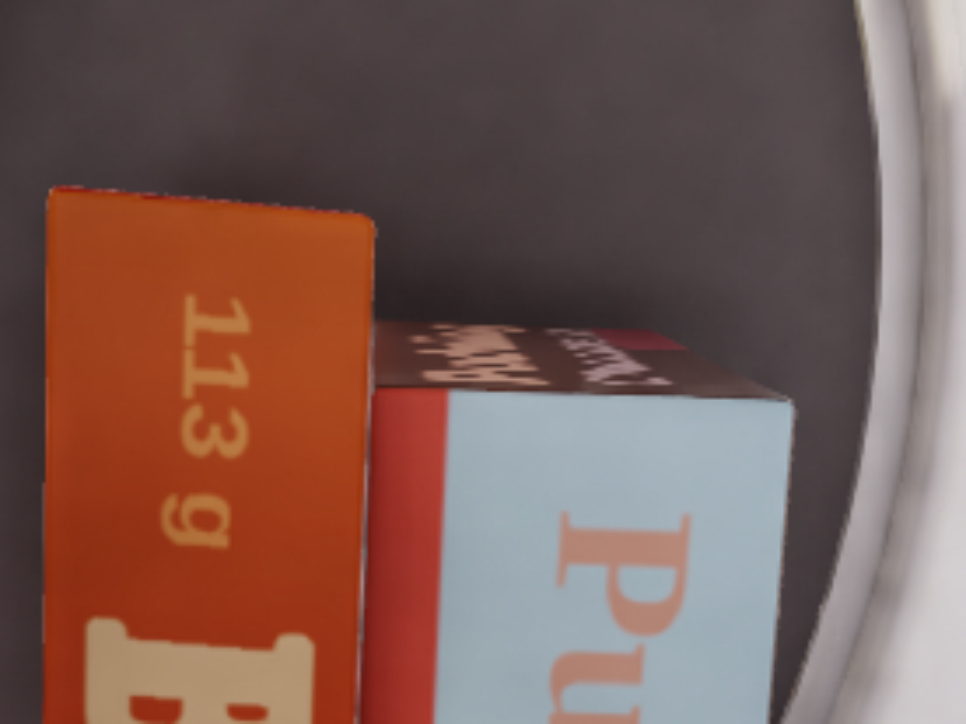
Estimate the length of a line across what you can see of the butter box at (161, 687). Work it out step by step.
Physical size ≈ 2.1 cm
Edges: (42, 687), (356, 689)
Size in pixels = sqrt((356 - 42)^2 + (689 - 687)^2) = 314 px
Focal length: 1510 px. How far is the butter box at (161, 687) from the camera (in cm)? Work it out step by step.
Depth = focal length * physical size / size in pixels = 1510 * 2.1 / 314 = 10.1 cm
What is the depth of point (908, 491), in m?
0.154
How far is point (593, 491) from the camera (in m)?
0.105
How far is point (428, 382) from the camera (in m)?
0.105
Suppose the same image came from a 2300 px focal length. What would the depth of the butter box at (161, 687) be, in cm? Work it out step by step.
Depth = focal length * physical size / size in pixels = 2300 * 2.1 / 314 = 15.4 cm
